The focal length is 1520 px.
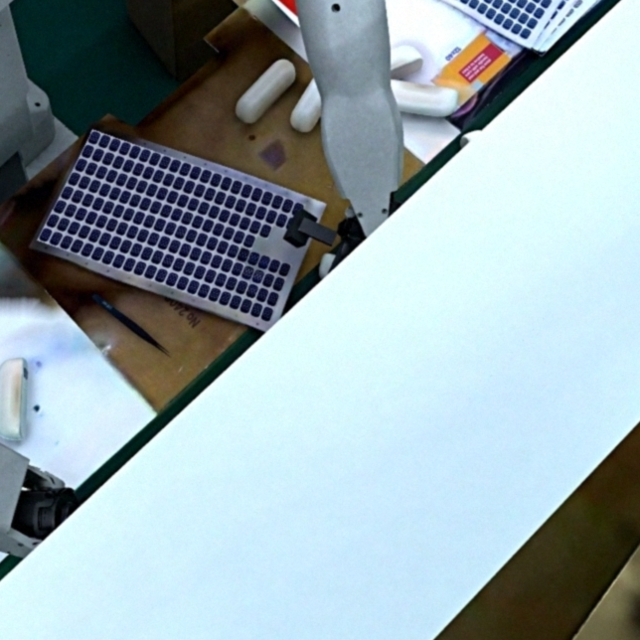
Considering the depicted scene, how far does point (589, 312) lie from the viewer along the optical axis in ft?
4.68

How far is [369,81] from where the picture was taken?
70.27 inches

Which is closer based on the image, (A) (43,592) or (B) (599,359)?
(A) (43,592)

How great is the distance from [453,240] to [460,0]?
2.885ft

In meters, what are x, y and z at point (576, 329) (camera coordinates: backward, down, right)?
(-1.419, 0.008, 0.237)

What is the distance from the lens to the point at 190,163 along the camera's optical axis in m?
2.12

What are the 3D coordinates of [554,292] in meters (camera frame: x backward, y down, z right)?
(-1.430, -0.026, 0.218)

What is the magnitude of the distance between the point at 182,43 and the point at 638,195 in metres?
1.60

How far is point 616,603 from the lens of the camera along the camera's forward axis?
1.94 meters

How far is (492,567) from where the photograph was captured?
134.1cm

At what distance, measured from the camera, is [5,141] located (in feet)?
7.02

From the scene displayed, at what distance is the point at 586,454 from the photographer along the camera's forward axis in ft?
4.53

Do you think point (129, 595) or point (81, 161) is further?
point (81, 161)

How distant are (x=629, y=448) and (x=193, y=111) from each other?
0.76 meters

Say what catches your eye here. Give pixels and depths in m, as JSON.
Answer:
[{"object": "white capsule", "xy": [268, 90], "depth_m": 2.128}, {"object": "dark blue label sheet", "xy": [167, 210], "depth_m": 2.094}]

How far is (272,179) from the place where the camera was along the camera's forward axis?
212.3 centimetres

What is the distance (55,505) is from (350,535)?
1.427ft

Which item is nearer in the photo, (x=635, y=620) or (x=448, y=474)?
(x=448, y=474)
